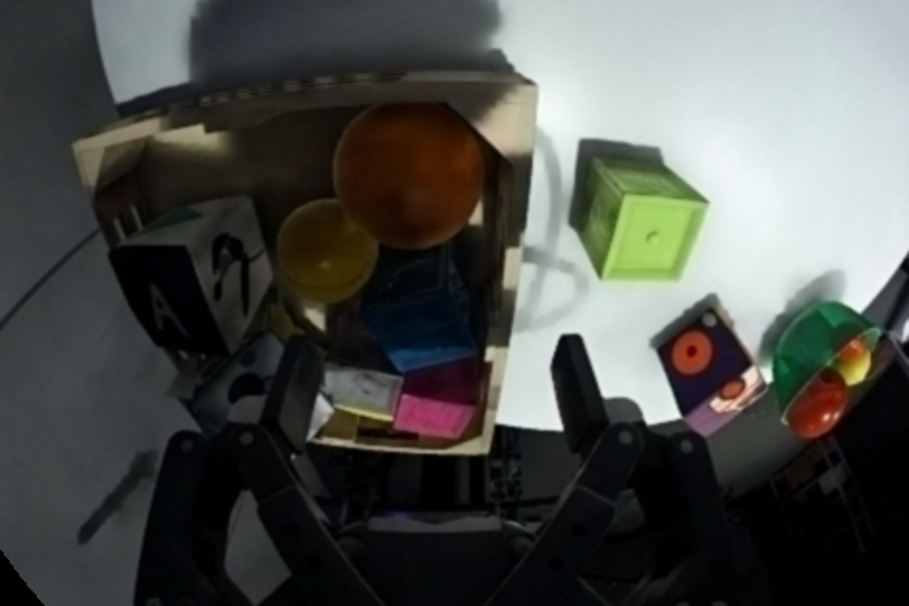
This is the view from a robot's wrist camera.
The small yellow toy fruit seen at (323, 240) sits 7.7 cm from the gripper's fingertips.
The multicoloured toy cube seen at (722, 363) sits 24.6 cm from the gripper's fingertips.
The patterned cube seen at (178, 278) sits 14.0 cm from the gripper's fingertips.
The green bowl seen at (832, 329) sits 39.4 cm from the gripper's fingertips.
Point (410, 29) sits 14.8 cm from the gripper's fingertips.
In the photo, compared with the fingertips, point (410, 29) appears higher.
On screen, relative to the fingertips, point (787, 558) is lower.
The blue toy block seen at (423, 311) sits 6.6 cm from the gripper's fingertips.
